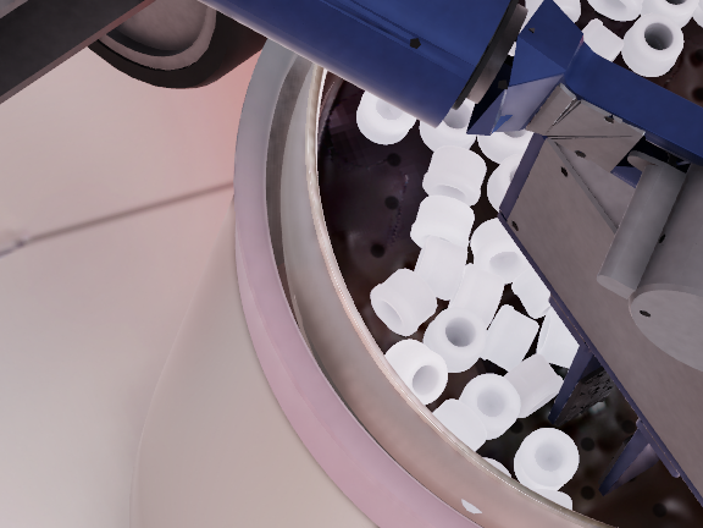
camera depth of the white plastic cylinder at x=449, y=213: 5 feet
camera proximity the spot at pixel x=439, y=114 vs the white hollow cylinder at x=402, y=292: the spot at pixel x=439, y=114
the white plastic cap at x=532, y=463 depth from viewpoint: 5 feet
